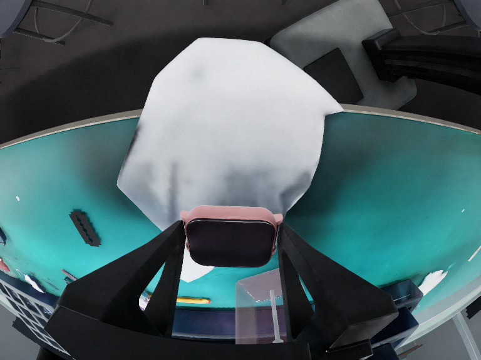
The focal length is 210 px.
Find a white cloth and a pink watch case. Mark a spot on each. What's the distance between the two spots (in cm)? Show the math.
White cloth: at (185, 136), depth: about 11.5 cm
Pink watch case: at (205, 227), depth: about 10.0 cm
Gap in the image plane: about 5.0 cm
Depth gap = 11.5 - 10.0 = 1.5 cm
Straight-line distance = sqrt(gap in the image plane^2 + depth gap^2) = sqrt(5.0^2 + 1.5^2) = 5.2 cm
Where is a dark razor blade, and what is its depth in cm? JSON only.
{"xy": [96, 240], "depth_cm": 16.0}
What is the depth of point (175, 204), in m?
0.14
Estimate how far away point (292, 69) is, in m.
0.10
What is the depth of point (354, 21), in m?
0.48
